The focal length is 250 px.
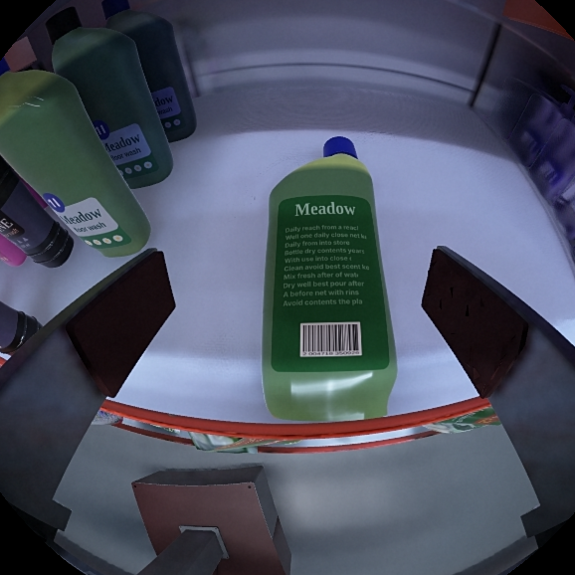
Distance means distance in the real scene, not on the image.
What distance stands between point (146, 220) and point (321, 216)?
0.507 feet

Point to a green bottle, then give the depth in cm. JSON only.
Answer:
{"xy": [321, 318], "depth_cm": 13.3}

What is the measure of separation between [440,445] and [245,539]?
1052 millimetres

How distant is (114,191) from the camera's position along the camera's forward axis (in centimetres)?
14.6

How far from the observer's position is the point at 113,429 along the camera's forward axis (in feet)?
3.582

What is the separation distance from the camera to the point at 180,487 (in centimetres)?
73.3

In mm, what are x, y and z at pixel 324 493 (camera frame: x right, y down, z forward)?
(173, 1026, 948)

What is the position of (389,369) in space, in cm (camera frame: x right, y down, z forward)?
(5.4, 4.4, 12.2)

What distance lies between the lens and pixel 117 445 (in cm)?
105.2

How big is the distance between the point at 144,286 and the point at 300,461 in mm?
1293

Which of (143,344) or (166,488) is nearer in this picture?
(143,344)

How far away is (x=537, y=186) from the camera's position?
22.6 centimetres

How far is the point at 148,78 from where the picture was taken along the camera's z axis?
18.7cm

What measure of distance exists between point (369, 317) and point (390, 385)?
3.9cm

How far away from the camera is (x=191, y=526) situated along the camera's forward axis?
2.119 feet

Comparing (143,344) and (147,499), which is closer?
(143,344)

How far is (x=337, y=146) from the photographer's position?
0.190 metres
